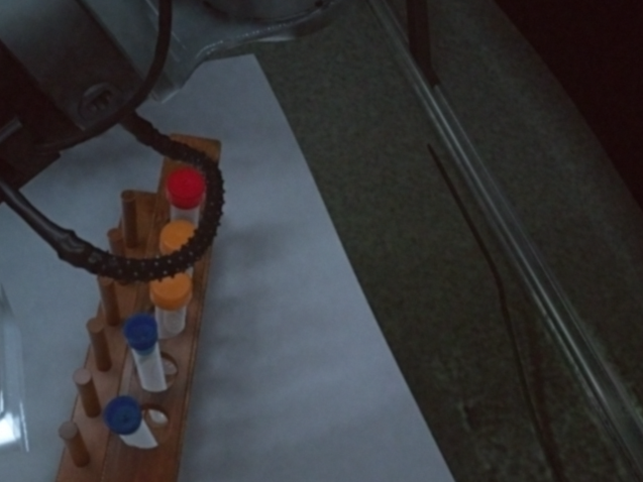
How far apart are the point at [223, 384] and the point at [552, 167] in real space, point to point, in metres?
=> 1.19
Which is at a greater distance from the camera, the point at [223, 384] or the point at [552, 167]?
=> point at [552, 167]
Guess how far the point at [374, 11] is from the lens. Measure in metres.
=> 1.60
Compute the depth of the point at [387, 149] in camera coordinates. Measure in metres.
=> 1.41
